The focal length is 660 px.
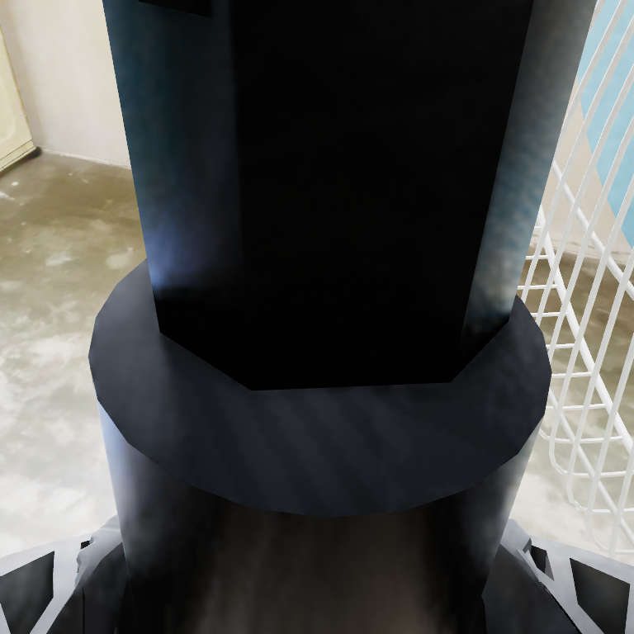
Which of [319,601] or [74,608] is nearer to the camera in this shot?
[319,601]

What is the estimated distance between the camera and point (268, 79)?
3.8 centimetres

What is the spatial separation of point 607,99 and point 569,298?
0.339 ft

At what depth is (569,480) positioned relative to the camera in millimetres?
164

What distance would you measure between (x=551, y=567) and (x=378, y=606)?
0.041 meters

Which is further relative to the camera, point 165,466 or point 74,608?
point 74,608

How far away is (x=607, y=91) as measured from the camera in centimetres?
21.3

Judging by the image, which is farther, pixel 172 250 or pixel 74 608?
pixel 74 608

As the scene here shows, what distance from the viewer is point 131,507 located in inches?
2.21

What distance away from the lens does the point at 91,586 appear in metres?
0.079

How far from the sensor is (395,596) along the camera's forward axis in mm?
53

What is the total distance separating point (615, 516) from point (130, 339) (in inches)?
4.75

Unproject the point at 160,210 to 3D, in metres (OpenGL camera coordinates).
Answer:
(-0.012, 0.008, -0.049)

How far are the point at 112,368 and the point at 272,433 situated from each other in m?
0.015

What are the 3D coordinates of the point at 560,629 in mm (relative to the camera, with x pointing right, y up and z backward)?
(26, -34, -71)

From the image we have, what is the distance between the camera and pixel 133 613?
8.6 cm

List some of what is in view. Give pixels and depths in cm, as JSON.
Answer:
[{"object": "fan stand", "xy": [307, 334], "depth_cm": 5.1}]

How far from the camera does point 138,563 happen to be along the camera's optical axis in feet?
0.205
